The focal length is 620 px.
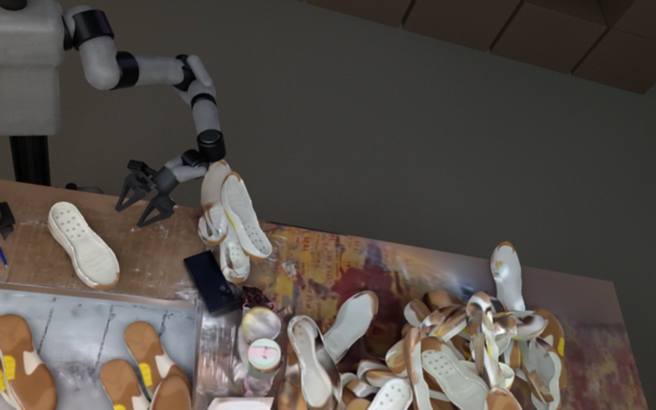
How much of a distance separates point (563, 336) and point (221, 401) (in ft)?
3.50

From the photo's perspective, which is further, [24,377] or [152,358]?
[152,358]

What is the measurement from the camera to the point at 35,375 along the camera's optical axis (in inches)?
55.58

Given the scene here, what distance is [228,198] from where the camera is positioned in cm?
174.6

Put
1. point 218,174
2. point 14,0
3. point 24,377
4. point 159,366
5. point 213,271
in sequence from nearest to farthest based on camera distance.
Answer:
1. point 14,0
2. point 24,377
3. point 159,366
4. point 213,271
5. point 218,174

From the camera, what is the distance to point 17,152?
183.7cm

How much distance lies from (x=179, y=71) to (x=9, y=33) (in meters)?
0.41

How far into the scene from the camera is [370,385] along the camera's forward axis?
5.023 feet

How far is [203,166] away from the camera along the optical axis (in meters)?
1.47

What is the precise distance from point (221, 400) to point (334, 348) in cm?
35.0

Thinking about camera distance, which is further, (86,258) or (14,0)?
(86,258)

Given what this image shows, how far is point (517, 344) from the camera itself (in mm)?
1674

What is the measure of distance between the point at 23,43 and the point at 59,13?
10.3 cm

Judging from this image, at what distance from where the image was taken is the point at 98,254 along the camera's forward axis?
5.184 ft

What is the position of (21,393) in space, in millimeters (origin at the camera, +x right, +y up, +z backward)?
(-679, -418, -1372)

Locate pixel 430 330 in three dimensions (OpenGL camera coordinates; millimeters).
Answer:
(258, -316, -1562)

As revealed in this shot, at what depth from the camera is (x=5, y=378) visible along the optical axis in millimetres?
1385
